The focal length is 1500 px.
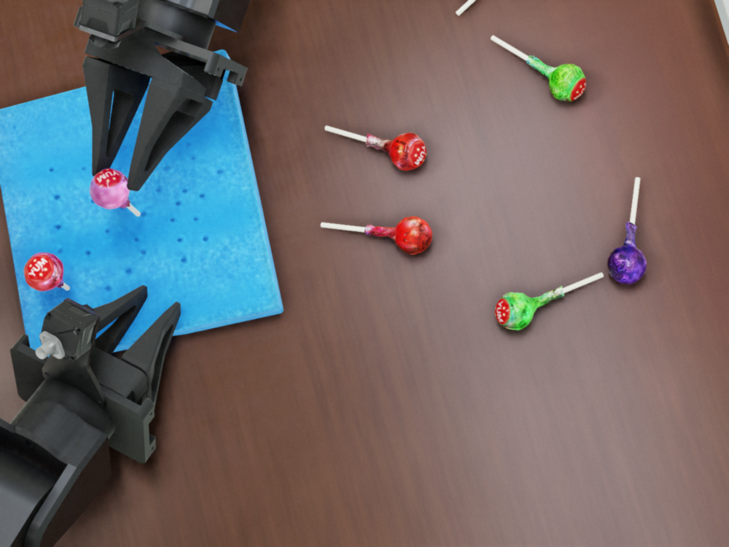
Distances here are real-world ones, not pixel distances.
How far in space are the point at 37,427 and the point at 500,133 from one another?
0.38 m

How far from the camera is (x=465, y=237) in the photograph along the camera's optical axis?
104.9cm

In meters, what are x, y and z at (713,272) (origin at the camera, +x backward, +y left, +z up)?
(-1.022, -0.238, 0.001)

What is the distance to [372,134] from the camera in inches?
42.28

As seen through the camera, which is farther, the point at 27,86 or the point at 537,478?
the point at 27,86

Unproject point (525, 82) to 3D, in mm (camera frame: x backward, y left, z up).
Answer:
(-1068, -115, 136)

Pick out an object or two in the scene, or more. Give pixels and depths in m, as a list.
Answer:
- purple lollipop (630, 266): 1.004 m
- green lollipop (561, 85): 1.039 m
- pink lollipop (113, 182): 0.973 m
- red lollipop (413, 242): 1.029 m

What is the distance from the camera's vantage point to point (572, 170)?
1050 mm

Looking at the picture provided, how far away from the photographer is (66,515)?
94.2 cm

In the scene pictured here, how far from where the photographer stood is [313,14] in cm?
110.0

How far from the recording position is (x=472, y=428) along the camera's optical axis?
101.9 cm

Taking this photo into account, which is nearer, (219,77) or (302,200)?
(219,77)

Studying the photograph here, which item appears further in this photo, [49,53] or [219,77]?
[49,53]

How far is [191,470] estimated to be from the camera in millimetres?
1038

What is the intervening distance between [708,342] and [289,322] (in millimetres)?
288

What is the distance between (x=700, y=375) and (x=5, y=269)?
49.8cm

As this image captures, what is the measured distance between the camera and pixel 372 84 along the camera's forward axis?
42.60 inches

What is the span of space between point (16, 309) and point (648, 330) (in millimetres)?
448
